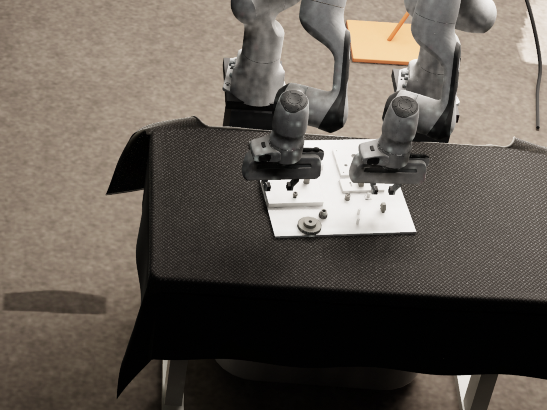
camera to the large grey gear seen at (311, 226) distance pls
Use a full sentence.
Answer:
The depth of the large grey gear seen at (311, 226) is 4.35 meters.
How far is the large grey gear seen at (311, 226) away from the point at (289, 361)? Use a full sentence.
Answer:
Measured in 3D, the distance from the large grey gear seen at (311, 226) to the point at (289, 361) is 0.36 meters.
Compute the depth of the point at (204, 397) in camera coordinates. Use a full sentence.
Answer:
Relative to the camera, the point at (204, 397) sits at a depth of 4.95 meters.
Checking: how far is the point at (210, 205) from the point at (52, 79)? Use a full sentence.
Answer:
The estimated distance from the point at (52, 79) to the point at (210, 205) is 1.77 meters.
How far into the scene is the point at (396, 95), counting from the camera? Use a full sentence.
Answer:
The camera sees the point at (396, 95) at a depth of 4.32 meters.
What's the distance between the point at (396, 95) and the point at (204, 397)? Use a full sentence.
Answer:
The point at (396, 95) and the point at (204, 397) are 1.18 meters apart.
